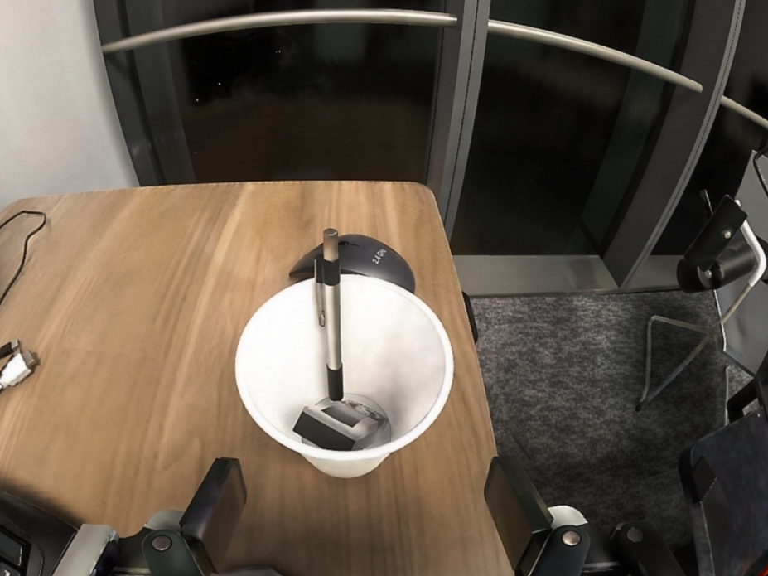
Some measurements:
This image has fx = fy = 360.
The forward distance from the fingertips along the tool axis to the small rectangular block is 25 mm.
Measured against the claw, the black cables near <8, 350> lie left.
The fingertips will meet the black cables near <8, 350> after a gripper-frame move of 344 mm to the left, 35 mm down and 103 mm forward.
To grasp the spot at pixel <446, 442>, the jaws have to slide right.
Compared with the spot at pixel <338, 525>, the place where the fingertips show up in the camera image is higher.
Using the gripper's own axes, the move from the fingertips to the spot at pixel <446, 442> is 55 mm to the right, 61 mm down and 84 mm forward.
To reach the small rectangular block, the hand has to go left.
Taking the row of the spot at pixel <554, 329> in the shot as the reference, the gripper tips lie below it.
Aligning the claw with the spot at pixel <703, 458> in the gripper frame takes 271 mm to the right and 91 mm down.
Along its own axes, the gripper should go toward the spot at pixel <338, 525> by 14 mm to the left and 90 mm down.
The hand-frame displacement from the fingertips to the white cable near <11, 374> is 312 mm to the left, 44 mm down and 79 mm forward.
